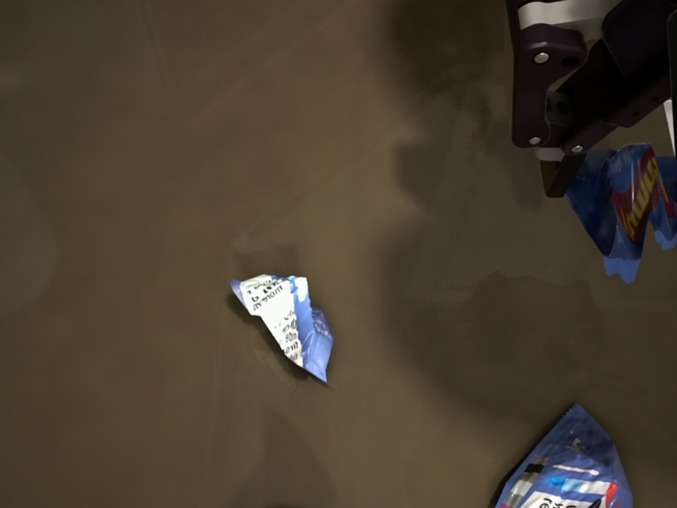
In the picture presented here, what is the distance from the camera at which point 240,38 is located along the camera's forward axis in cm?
44.1

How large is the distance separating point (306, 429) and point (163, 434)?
2.57 inches

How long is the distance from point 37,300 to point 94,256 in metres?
0.035

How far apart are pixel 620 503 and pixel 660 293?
120 mm

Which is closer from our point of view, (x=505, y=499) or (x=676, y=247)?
(x=505, y=499)

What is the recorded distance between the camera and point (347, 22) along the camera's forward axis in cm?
44.9

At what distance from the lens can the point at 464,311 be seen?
36.5 cm

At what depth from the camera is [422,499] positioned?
0.324 m

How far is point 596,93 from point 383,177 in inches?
5.98

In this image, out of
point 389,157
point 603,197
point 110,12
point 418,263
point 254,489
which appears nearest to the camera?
point 603,197

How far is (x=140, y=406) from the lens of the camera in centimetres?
33.8

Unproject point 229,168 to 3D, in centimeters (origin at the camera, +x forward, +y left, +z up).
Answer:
(39.8, 6.0, 4.7)

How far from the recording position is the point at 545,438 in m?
0.333

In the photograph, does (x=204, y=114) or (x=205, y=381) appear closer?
(x=205, y=381)

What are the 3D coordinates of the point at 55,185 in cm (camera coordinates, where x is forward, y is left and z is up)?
(39.0, 15.2, 3.7)

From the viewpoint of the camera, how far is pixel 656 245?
0.386 m

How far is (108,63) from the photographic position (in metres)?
0.428
